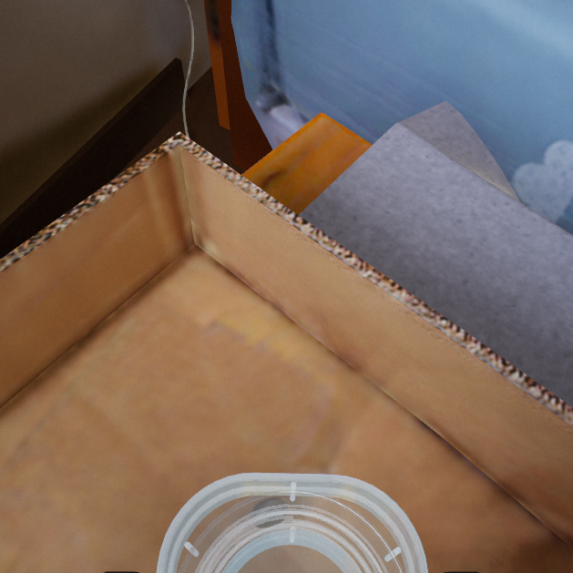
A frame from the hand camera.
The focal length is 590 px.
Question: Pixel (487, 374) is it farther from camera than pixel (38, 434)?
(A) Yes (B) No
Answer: B

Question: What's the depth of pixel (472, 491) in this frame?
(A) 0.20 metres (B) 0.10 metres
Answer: A

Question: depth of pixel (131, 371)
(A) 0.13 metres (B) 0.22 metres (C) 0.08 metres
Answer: B

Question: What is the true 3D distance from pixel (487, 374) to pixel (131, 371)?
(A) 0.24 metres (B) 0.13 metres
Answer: B

